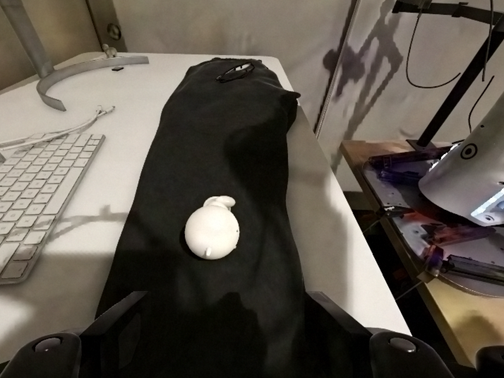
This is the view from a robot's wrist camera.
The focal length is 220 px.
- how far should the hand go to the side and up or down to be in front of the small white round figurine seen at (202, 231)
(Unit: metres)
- left: 0.019 m, then up: 0.031 m
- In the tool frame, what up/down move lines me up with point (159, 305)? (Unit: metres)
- down: 0.027 m
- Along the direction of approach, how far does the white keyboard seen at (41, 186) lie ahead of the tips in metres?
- 0.183 m
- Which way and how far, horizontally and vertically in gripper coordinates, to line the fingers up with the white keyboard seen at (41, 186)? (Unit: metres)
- left: 0.241 m, then up: 0.082 m
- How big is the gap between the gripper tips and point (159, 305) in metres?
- 0.092 m
